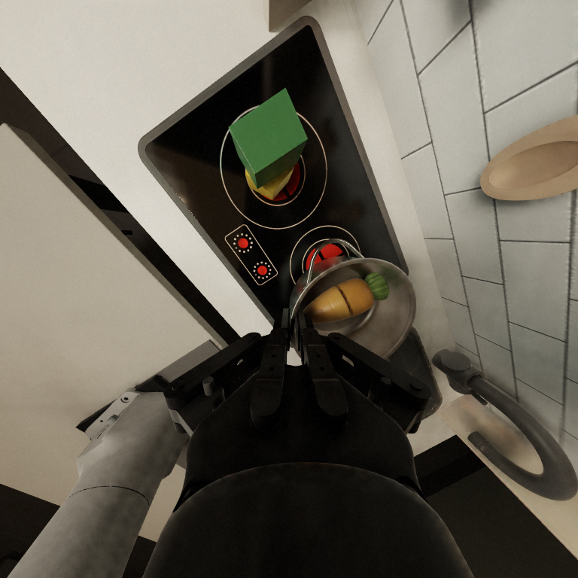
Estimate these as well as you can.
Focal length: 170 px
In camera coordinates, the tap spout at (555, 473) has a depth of 7 inches.
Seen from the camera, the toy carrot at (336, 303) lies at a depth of 6 inches.
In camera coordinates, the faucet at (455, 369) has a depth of 10 inches.
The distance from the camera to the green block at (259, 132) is 4 inches.
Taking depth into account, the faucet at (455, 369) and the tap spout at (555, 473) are 4 inches apart.
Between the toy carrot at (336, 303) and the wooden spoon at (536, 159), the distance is 6 inches.
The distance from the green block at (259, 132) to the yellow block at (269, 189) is 2 inches.
